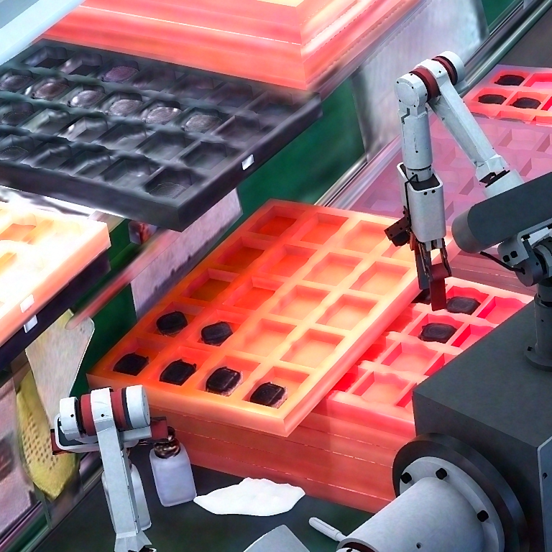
- what is distance between the white wad @ x=247, y=499 and pixel x=433, y=362
Roughly is fine.
- 0.3 m
- Find the depth of pixel x=250, y=272.
(A) 6.4 m
(B) 13.3 m
(C) 3.1 m
- C
- Find the depth of the white wad @ x=247, y=499.
(A) 5.4 m
(B) 2.9 m
- B
- Between pixel x=433, y=362 and pixel x=519, y=483, what's closest to the camera?
(A) pixel x=433, y=362
(B) pixel x=519, y=483
- B
- What's the camera's distance to pixel x=40, y=460?
(A) 1.8 m
(B) 4.6 m
(C) 2.9 m
- C
- Quick one: depth of pixel x=175, y=36?
(A) 0.7 m
(B) 2.9 m
(C) 1.8 m
(D) 1.2 m
- B
- Checking: how far is pixel x=34, y=223 from my camera right now?
(A) 1.3 m
(B) 2.6 m
(C) 0.7 m
(D) 0.3 m
- B
